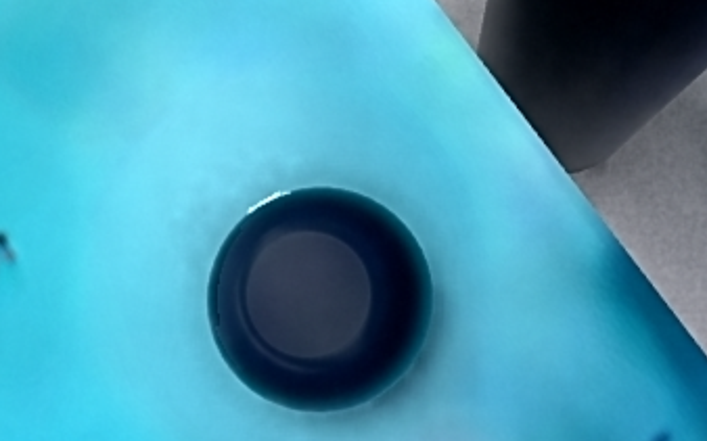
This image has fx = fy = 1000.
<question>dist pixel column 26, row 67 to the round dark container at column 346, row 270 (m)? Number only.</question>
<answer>0.119</answer>
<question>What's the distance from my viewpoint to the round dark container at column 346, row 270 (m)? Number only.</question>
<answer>0.248</answer>
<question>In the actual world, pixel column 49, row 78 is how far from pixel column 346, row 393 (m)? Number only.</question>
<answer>0.127</answer>
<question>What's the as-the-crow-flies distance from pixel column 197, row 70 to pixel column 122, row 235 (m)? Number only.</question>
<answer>0.052</answer>
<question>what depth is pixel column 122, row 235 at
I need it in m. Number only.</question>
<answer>0.287</answer>
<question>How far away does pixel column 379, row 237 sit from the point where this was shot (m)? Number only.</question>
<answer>0.252</answer>
